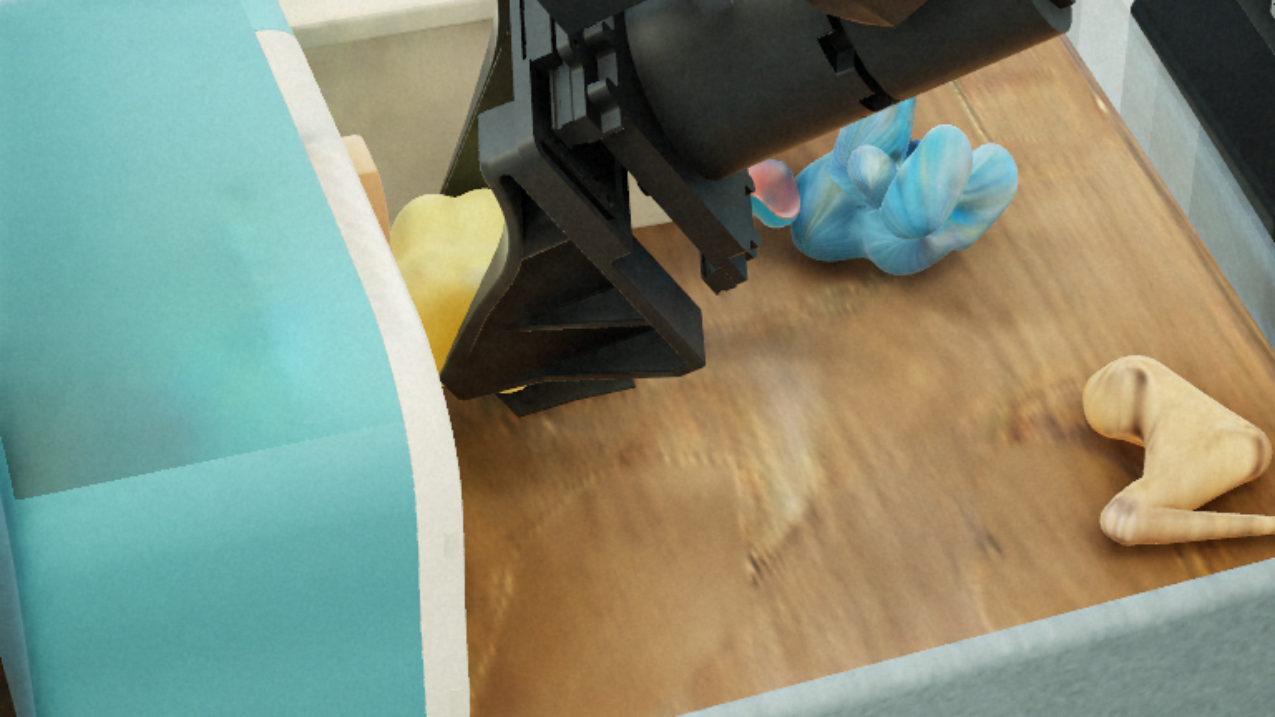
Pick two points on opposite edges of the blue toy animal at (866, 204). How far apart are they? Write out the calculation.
Actual size ≈ 6.9 cm
Opposite edges: (792, 237), (1002, 146)
Apparent size = √((1002 − 792)² + (237 − 146)²) = 229 px
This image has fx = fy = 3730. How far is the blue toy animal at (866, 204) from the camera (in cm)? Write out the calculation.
Distance = focal length × actual size / apparent size = 3730 × 6.9 / 229 = 112.4 cm
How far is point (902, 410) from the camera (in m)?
1.090
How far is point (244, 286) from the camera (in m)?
0.893
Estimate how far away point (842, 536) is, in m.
1.049
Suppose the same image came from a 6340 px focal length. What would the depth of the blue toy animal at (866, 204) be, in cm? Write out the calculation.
Distance = focal length × actual size / apparent size = 6340 × 6.9 / 229 = 191.0 cm
